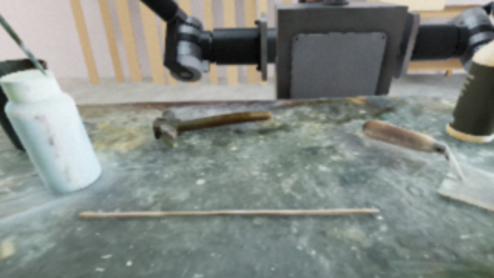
Camera-to-scraper range? Report lengths in inches. About 14.4 inches.
What's your best estimate of how long the white bottle at 57,124 is? Report lengths in inches. About 4.6 inches.
I'm wondering how far the white topped bottle at 480,93 is from the white bottle at 57,124. Report lengths in inches. About 23.3 inches.
